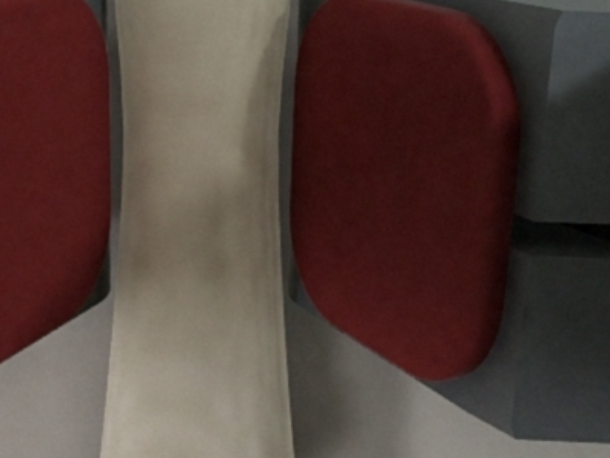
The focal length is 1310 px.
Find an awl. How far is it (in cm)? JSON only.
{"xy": [216, 51], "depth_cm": 11.9}
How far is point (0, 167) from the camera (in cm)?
10.8
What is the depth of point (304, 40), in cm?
12.0
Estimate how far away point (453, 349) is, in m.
0.11
